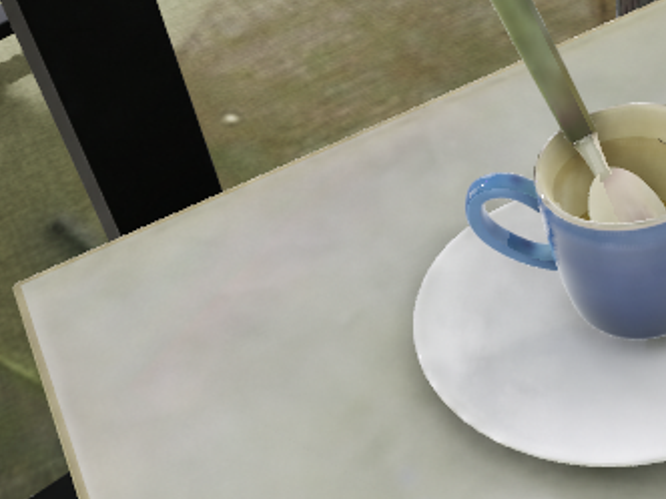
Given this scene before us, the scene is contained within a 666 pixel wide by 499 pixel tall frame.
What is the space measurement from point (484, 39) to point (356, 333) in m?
1.04

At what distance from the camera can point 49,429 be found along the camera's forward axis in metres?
1.06

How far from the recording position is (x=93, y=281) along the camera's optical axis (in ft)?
1.62

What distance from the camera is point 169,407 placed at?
1.405ft

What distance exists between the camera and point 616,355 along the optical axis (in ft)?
1.30

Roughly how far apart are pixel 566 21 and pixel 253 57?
1.418ft

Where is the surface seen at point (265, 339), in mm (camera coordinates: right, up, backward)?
(-28, -38, -445)

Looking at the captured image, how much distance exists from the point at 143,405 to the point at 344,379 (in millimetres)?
83

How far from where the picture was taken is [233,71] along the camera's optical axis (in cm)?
147.9

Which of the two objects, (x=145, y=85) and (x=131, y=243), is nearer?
(x=131, y=243)

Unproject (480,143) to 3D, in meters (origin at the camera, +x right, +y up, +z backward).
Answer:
(0.071, 0.051, -0.512)

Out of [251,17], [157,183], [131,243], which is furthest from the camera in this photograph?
[251,17]

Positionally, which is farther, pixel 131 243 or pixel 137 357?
pixel 131 243

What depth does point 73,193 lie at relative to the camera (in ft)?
4.40

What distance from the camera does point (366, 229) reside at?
0.48 metres

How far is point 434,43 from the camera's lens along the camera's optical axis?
1.43m

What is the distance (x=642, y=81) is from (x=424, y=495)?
254 mm
